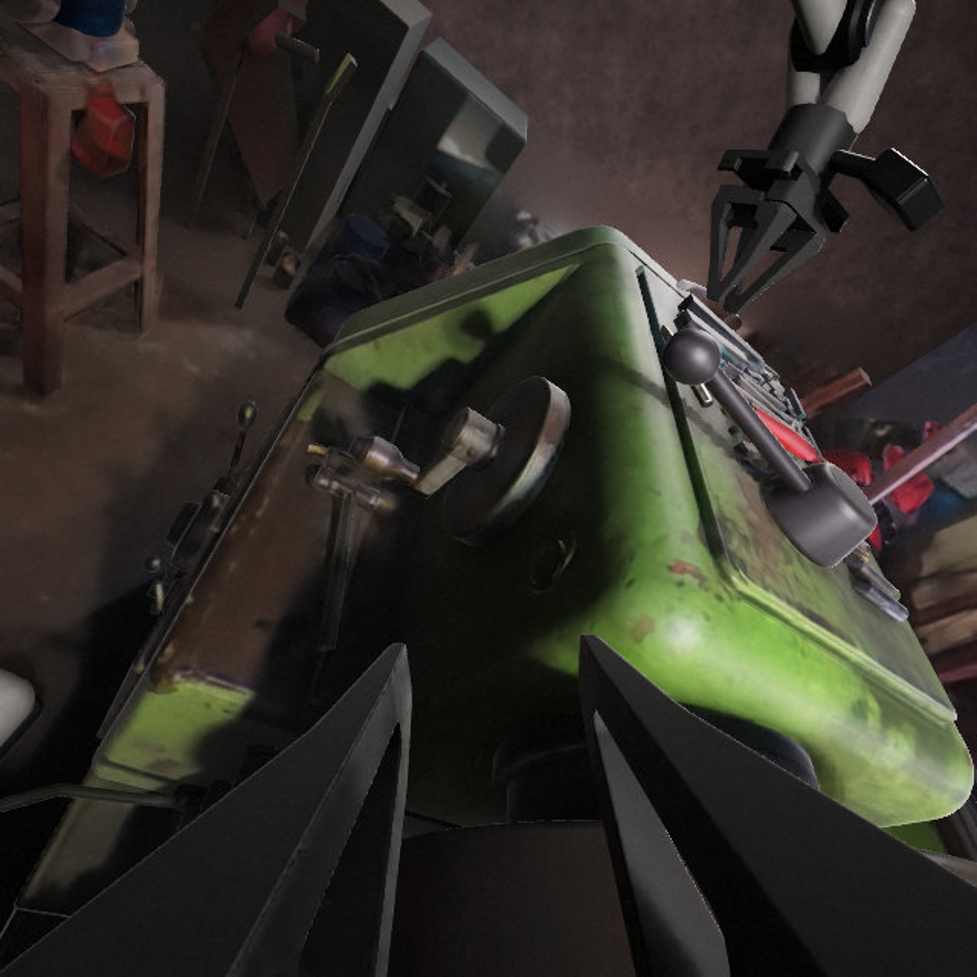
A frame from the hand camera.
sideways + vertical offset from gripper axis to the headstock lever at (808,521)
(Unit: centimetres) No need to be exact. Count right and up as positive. (+24, -11)
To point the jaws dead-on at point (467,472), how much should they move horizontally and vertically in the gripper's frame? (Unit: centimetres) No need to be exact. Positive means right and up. (-1, -14)
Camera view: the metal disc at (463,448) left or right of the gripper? left
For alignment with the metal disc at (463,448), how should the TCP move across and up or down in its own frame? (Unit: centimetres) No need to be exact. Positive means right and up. (-1, -9)
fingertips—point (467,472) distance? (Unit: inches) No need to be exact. 17
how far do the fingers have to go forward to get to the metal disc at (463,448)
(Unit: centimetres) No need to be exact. 38
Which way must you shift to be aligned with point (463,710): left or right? left
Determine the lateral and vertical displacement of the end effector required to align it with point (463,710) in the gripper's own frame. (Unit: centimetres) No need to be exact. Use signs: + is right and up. (-1, -24)
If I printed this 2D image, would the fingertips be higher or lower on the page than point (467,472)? lower
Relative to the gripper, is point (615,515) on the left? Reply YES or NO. NO
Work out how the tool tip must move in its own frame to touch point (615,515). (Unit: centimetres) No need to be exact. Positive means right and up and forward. (+9, -8, +23)
